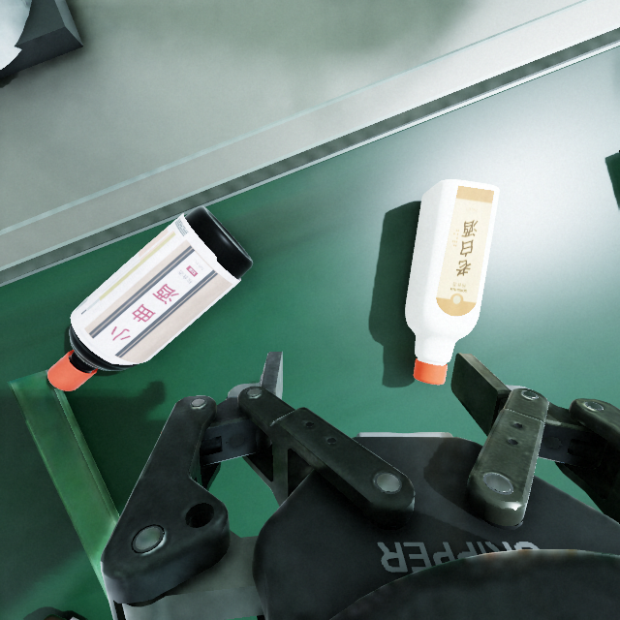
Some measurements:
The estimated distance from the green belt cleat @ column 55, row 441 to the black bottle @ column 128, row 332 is 16.1 cm.
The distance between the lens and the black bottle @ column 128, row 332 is 25.6 cm.
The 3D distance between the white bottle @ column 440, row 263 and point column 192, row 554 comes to 26.3 cm.
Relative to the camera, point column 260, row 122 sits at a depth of 30.7 cm.
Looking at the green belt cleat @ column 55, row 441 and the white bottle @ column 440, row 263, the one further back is the green belt cleat.
